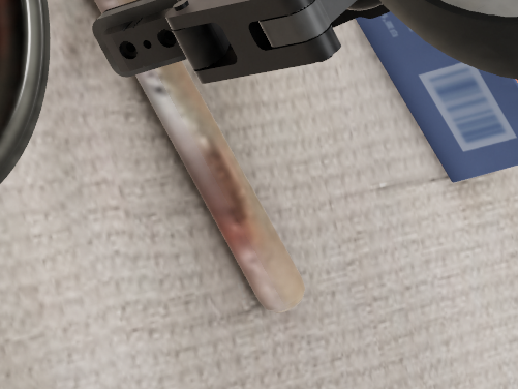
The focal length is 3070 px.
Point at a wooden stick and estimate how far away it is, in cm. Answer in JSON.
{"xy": [287, 282], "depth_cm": 104.4}
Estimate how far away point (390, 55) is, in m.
1.149
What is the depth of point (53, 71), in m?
1.001
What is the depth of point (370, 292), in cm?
110.9
